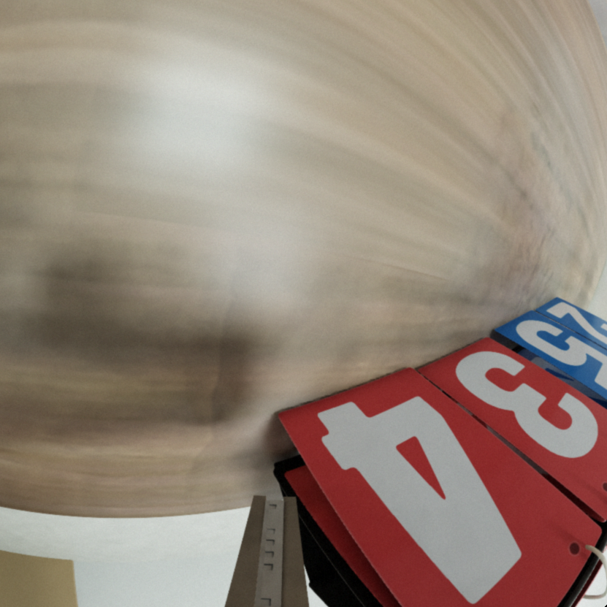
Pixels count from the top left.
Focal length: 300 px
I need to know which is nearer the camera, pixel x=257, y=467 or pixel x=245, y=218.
Pixel x=245, y=218
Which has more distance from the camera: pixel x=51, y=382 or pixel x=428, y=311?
Pixel x=428, y=311
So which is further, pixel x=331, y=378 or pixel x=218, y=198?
Pixel x=331, y=378
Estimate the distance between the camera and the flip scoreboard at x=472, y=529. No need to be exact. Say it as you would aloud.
Seven centimetres
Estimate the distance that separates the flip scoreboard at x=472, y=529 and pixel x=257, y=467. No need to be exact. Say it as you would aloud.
Eleven centimetres
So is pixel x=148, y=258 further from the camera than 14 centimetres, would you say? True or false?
False
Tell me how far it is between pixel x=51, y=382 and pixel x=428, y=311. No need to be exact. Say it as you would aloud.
Seventeen centimetres
